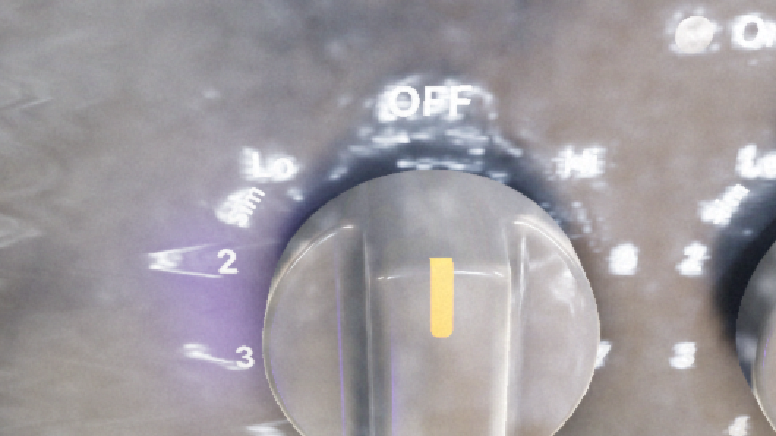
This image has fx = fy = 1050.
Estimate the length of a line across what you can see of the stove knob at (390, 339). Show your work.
True span ≈ 5.0 cm
Edges: (273, 273), (554, 432)
Span in the image = √((554 - 273)² + (432 - 273)²) = 323 px
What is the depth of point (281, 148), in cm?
15.7
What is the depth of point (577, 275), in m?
0.15
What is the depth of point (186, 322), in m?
0.17
